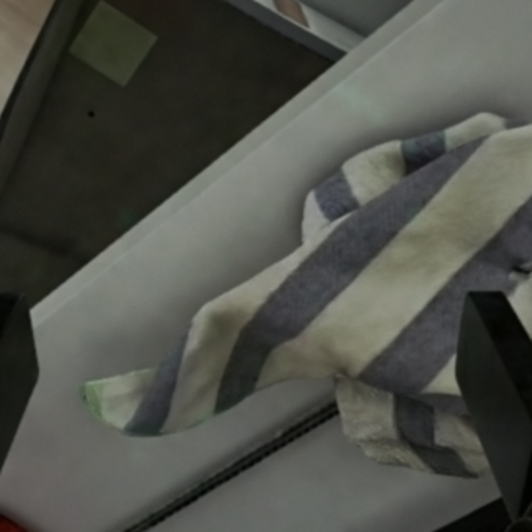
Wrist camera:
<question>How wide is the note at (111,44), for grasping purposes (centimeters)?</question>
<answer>4.9 cm, roughly.</answer>
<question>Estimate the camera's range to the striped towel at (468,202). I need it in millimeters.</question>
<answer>Around 282 mm.</answer>
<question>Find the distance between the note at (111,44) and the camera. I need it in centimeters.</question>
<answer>Depth: 52.2 cm.</answer>
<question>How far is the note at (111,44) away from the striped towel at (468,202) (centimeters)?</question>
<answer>approx 32.7 cm</answer>
